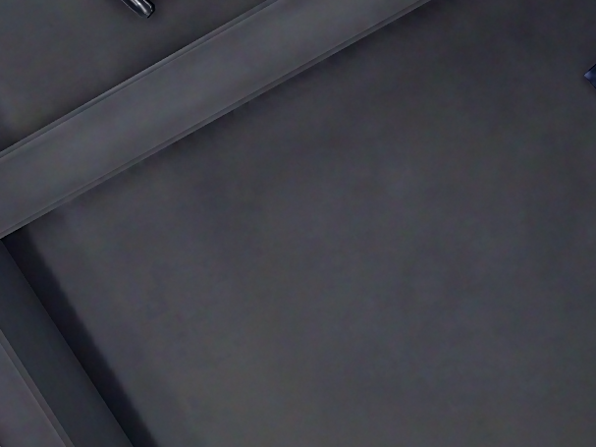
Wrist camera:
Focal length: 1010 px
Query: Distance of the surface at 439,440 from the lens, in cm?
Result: I'd estimate 21.9 centimetres.
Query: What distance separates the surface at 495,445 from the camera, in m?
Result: Depth: 0.219 metres.
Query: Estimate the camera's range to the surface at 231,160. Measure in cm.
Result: Depth: 20.7 centimetres.
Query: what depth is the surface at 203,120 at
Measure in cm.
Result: The depth is 18.2 centimetres.
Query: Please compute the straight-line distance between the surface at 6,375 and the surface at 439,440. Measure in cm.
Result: About 9.1 centimetres.
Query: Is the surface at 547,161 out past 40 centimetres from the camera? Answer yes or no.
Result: No
